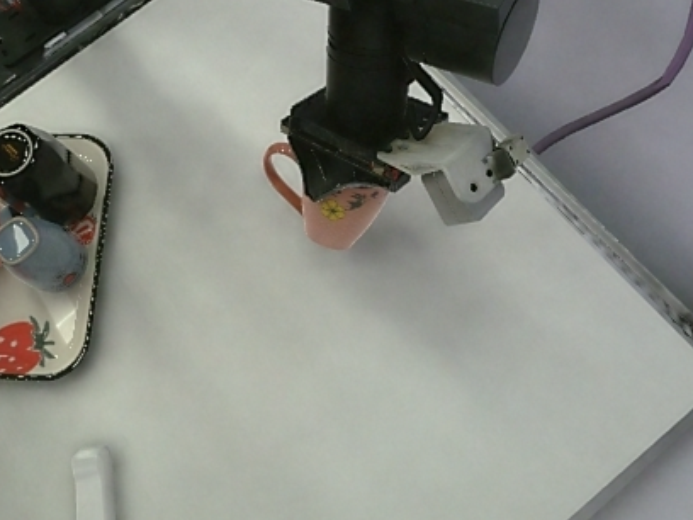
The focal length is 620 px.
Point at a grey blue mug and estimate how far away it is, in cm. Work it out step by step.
Position in the image: (19, 245)
Edges: (25, 283), (49, 222)
Apparent size = √((49 - 25)² + (283 - 222)²) = 66 px
Actual size ≈ 6.4 cm
Distance = focal length · actual size / apparent size = 620 · 6.4 / 66 = 60.1 cm
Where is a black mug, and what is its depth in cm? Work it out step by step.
Position in the image: (28, 179)
Edges: (12, 207), (62, 144)
Apparent size = √((62 - 12)² + (207 - 144)²) = 80 px
Actual size ≈ 7.8 cm
Distance = focal length · actual size / apparent size = 620 · 7.8 / 80 = 60.5 cm
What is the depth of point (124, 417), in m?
0.609
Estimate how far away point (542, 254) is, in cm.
61.3
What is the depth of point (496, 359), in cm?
58.9
